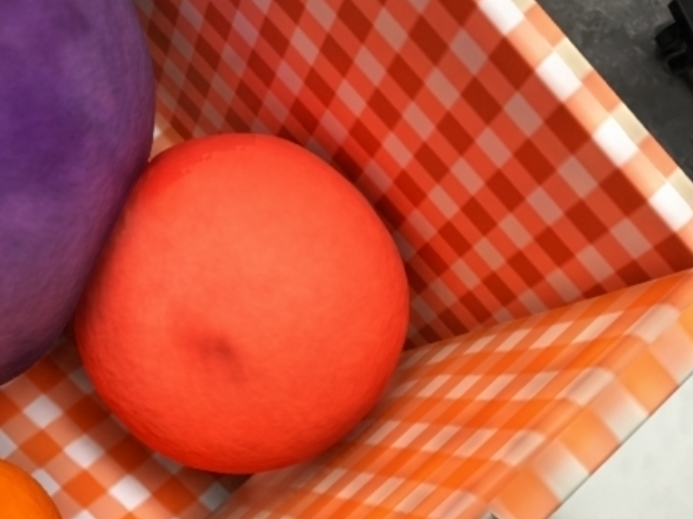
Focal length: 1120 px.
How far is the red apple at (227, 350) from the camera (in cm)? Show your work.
True span: about 5.4 cm
Edge pixels: (172, 460), (323, 160)
Span in pixels = sqrt((323 - 172)^2 + (460 - 160)^2) = 336 px
Distance = focal length * true span / span in pixels = 1120 * 5.4 / 336 = 18.0 cm
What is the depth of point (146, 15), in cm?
20.3
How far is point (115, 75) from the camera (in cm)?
16.7
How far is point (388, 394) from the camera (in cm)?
19.9
